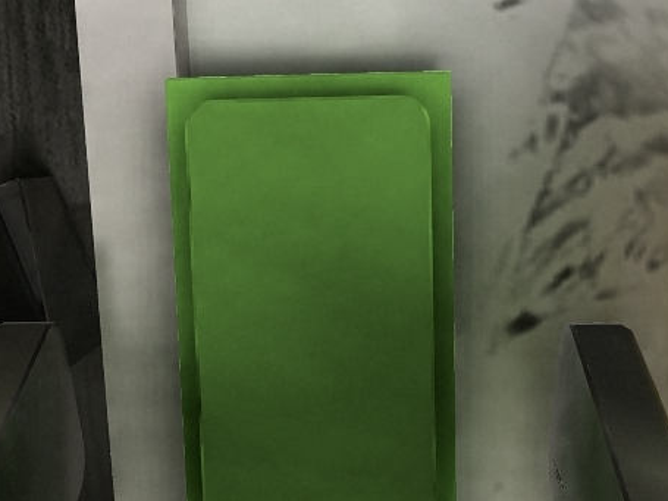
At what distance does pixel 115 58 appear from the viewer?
135mm

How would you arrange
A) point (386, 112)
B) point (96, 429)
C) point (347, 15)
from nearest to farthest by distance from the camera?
point (386, 112) < point (347, 15) < point (96, 429)

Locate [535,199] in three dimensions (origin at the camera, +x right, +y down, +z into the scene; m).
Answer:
(0.027, -0.007, 0.138)

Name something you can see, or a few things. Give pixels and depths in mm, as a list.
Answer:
- green block (267, 272): 115 mm

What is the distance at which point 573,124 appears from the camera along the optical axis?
0.450ft

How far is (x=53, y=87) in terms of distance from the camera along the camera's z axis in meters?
1.528

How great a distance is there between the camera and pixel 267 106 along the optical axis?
11.4 cm

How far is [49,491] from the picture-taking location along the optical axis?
106mm

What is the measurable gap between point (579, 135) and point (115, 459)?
0.075m

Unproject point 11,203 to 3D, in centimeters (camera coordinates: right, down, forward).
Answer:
(-47.1, -6.8, 154.1)

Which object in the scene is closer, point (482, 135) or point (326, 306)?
point (326, 306)

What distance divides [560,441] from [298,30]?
6.2 centimetres

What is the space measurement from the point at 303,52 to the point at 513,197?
0.033 meters

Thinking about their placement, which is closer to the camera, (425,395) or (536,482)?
(425,395)

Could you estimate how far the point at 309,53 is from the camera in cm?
13.7

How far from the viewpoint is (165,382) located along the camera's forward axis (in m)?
0.139

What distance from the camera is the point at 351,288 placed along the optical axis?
0.115 m
